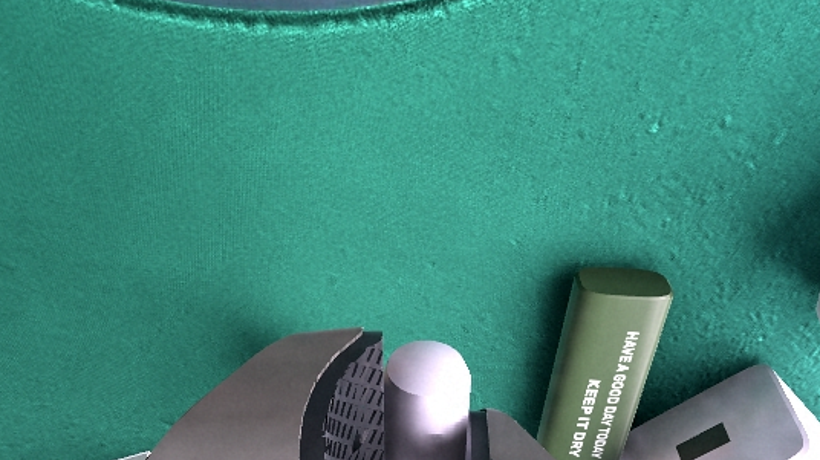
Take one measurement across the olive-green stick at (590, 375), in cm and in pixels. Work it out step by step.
True size ≈ 2.3 cm
Opposite edges: (554, 364), (642, 392)
Apparent size = √((642 - 554)² + (392 - 364)²) = 92 px
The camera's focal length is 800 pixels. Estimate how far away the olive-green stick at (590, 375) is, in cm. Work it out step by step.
Depth = focal length · true size / apparent size = 800 · 2.3 / 92 = 20.0 cm
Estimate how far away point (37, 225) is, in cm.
18.7
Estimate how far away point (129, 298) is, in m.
0.199
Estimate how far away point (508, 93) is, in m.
0.169
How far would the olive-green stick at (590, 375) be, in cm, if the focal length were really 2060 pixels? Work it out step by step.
Depth = focal length · true size / apparent size = 2060 · 2.3 / 92 = 51.5 cm
